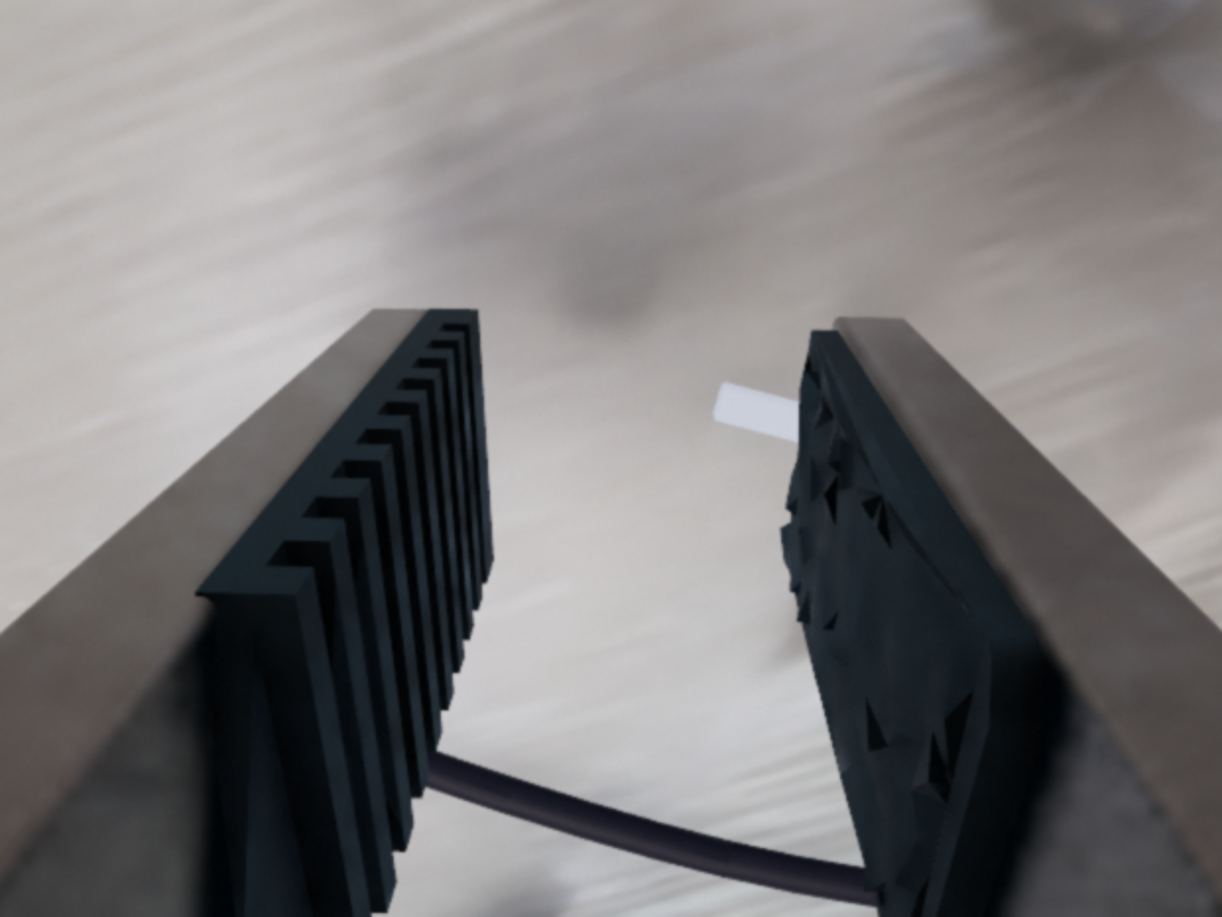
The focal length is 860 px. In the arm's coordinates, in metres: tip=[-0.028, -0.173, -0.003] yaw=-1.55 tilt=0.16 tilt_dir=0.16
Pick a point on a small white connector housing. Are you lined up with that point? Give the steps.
Small white connector housing: pixel (776, 416)
Going straight down, the gripper lands at: (645, 357)
Gap right in the image ≈ 0.018 m
Gap up in the image ≈ -0.006 m
Image right, in the arm's axes = (cos(yaw), sin(yaw)) = (cos(-1.55), sin(-1.55)) = (0.021, -1.000)
Image up, in the arm's axes = (-sin(yaw), cos(yaw)) = (1.000, 0.021)
Move = gap right × image right + gap up × image up = 0.018 × (0.021, -1.000) + (-0.006) × (1.000, 0.021) = (-0.006, -0.018) m
Goal = tip + move = (-0.028, -0.173) + (-0.006, -0.018) = (-0.034, -0.191) m
Length of the move = √((-0.006)² + (-0.018)²) = 0.019 m
Lined up (within 0.02 m)? 0.019 < 0.02, so yes
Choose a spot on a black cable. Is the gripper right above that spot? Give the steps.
Black cable: pixel (567, 819)
Going straight down, the gripper lands at: (645, 357)
Gap right in the image ≈ -0.009 m
Gap up in the image ≈ -0.070 m
Image right, in the arm's axes = (cos(yaw), sin(yaw)) = (cos(-1.55), sin(-1.55)) = (0.021, -1.000)
Image up, in the arm's axes = (-sin(yaw), cos(yaw)) = (1.000, 0.021)
Move = gap right × image right + gap up × image up = -0.009 × (0.021, -1.000) + (-0.070) × (1.000, 0.021) = (-0.070, 0.008) m
Goal = tip + move = (-0.028, -0.173) + (-0.070, 0.008) = (-0.098, -0.165) m
Length of the move = √((-0.070)² + 0.008²) = 0.070 m
Lined up (within 0.02 m)? 0.070 ≥ 0.02, so no
